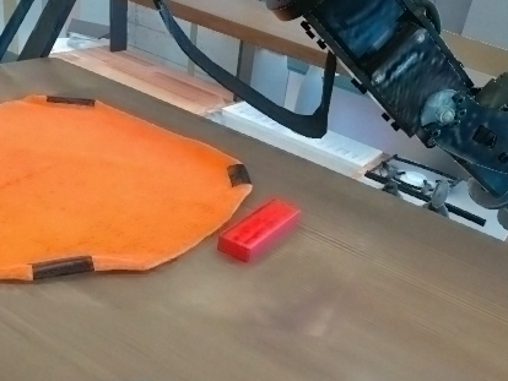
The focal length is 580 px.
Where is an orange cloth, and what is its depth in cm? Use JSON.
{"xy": [57, 162], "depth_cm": 51.5}
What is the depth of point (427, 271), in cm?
48.9
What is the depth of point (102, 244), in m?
0.426
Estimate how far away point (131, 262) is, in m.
0.407
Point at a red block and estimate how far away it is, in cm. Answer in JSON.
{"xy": [276, 215], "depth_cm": 48.7}
